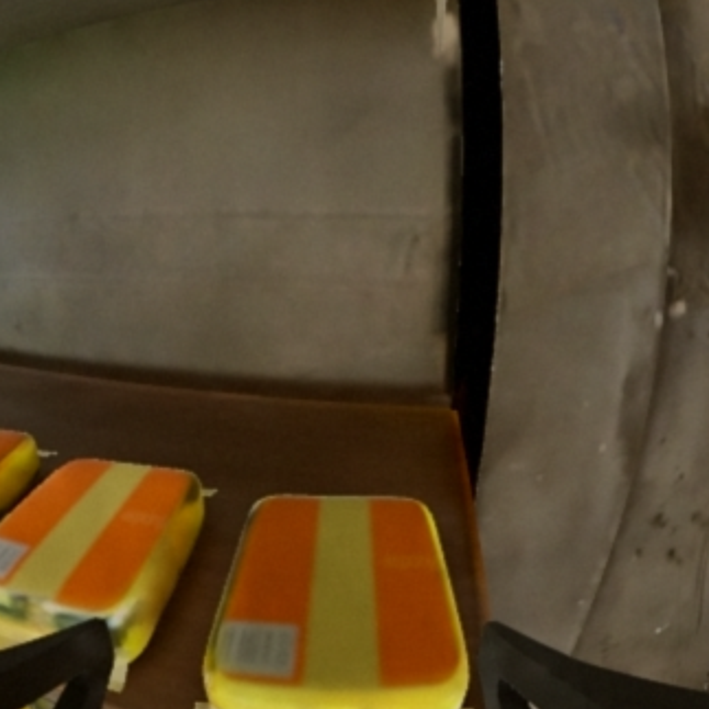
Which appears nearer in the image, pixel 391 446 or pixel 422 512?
pixel 422 512

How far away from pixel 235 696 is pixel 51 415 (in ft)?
1.019

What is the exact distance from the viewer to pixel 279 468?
0.299 metres

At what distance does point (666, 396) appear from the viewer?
1.286ft

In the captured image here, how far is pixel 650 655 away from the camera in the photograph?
0.488 m

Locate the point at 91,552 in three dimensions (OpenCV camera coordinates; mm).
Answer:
(-99, 78, 162)

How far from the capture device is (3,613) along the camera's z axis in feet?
0.430

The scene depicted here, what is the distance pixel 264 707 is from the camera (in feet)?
0.384

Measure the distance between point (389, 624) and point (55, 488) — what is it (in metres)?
0.162

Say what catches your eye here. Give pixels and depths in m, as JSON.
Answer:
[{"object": "yellow sponge pack", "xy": [374, 653], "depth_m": 0.134}]

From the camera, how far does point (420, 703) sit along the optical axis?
0.118m

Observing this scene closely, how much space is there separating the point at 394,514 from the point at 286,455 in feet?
0.401

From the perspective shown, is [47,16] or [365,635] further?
[47,16]

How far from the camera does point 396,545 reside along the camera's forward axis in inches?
7.42

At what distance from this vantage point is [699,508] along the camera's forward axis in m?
0.420

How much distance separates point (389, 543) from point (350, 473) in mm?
108

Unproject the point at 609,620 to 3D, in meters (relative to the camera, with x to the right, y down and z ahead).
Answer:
(0.297, 0.314, 0.474)
